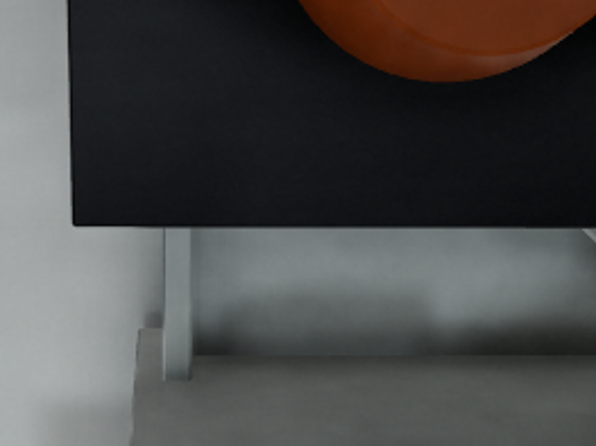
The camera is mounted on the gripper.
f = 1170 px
Which is the far one, the spot at 227,286 or the spot at 452,28?
(A) the spot at 227,286 (B) the spot at 452,28
(A)
In three-dimensional space, how far apart are the spot at 227,286 and the spot at 384,10?
(A) 6 centimetres (B) 11 centimetres
(A)
Between the spot at 171,397 and the spot at 295,91, what's closest to the camera?
(A) the spot at 171,397 (B) the spot at 295,91
(B)
Measure the straight-line distance from the spot at 452,28 to the spot at 171,397.
(A) 4 centimetres (B) 6 centimetres
(B)
Give me the depth of the spot at 522,311.
(A) 13 centimetres (B) 9 centimetres
(A)
So how much further back is the spot at 75,261 than the spot at 384,10, then?
(A) 5 centimetres (B) 7 centimetres
(B)
